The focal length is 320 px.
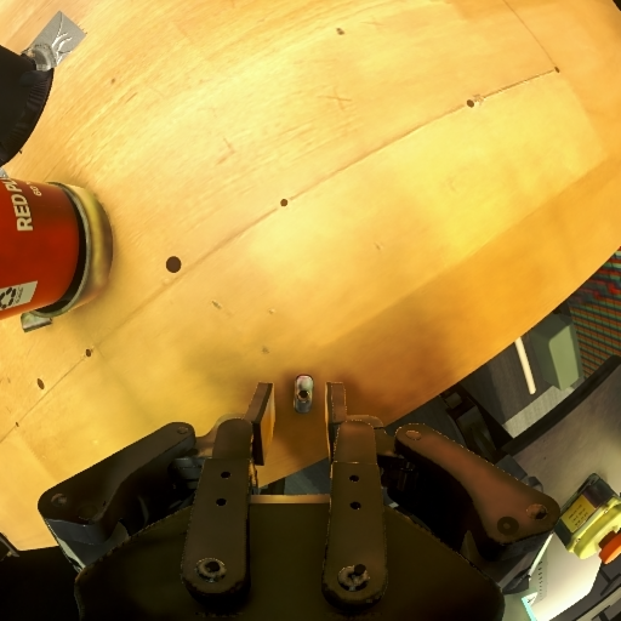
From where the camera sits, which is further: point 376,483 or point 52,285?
point 52,285

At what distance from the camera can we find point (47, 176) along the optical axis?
14.7 cm

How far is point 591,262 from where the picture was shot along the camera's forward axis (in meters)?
0.161

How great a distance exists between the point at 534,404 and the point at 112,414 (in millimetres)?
1554

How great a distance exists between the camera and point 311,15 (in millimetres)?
129

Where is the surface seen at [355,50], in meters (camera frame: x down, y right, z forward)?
(-0.148, 0.026, 0.136)

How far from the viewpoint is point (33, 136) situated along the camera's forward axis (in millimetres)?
139

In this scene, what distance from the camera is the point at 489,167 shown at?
0.150 meters

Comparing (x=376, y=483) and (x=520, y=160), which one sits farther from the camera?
(x=520, y=160)

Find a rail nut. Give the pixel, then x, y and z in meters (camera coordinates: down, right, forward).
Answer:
[305, 386], at (0.043, -0.003, 0.173)

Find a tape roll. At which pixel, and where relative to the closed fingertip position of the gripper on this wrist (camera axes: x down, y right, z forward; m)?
[85, 204], offset (-0.100, -0.118, -0.008)

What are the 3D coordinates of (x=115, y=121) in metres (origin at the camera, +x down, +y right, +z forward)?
(-0.114, -0.118, 0.142)

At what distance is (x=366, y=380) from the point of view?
6.94 inches

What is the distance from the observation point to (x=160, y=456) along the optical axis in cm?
7.9

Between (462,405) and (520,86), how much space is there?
0.900 feet

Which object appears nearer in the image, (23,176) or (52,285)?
(52,285)

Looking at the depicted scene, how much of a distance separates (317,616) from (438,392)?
0.534 ft

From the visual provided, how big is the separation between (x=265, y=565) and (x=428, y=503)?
0.177 feet

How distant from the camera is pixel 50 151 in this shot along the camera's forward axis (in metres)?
0.143
